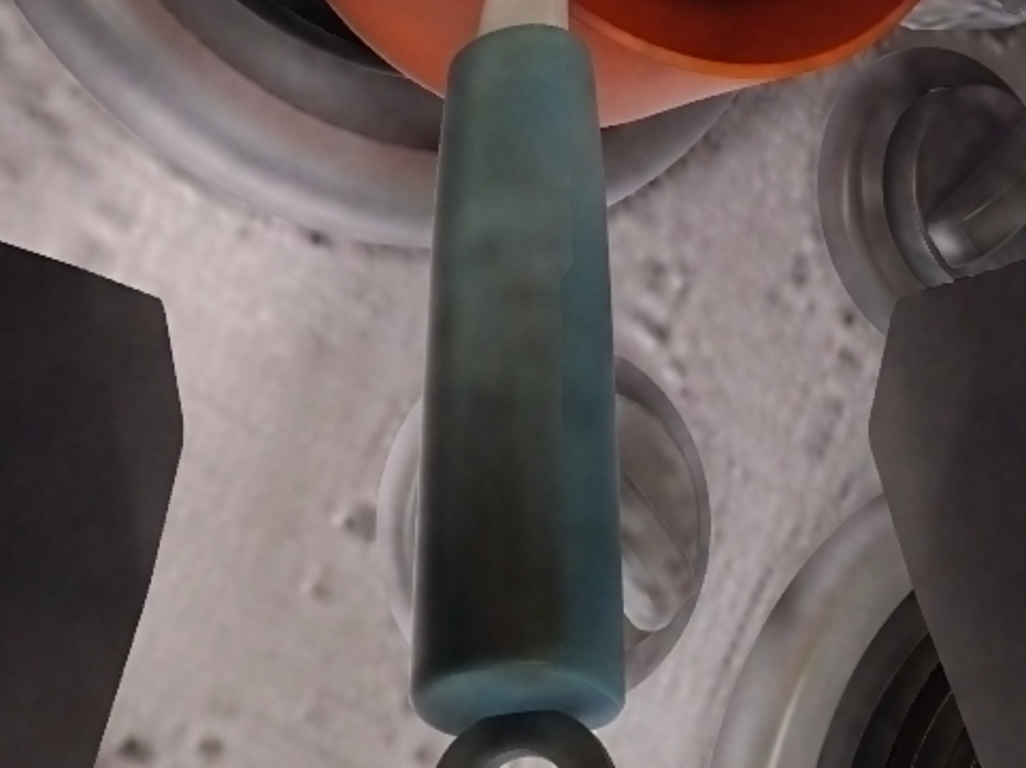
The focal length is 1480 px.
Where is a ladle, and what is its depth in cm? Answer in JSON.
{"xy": [516, 635], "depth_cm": 9.1}
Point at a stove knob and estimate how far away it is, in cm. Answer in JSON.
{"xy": [939, 209], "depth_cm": 24.2}
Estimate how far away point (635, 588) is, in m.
0.199
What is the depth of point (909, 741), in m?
0.220
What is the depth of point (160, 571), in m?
0.188
